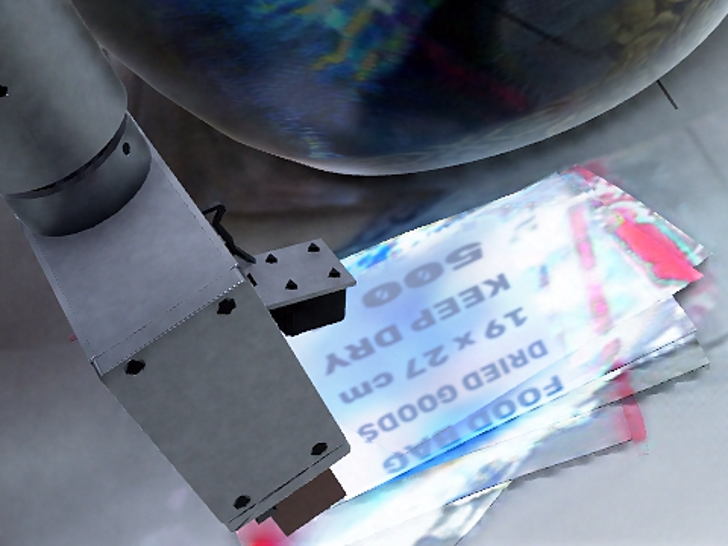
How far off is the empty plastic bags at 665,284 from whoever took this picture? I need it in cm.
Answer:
67.9 centimeters
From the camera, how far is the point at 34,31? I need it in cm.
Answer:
27.7 centimeters
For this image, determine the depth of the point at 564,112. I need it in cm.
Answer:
73.4 centimeters
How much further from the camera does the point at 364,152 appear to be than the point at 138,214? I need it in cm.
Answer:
43.2 centimeters
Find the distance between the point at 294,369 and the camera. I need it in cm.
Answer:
31.2 centimeters
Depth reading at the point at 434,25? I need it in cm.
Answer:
62.9 centimeters
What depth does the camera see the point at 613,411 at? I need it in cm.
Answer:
65.1 centimeters
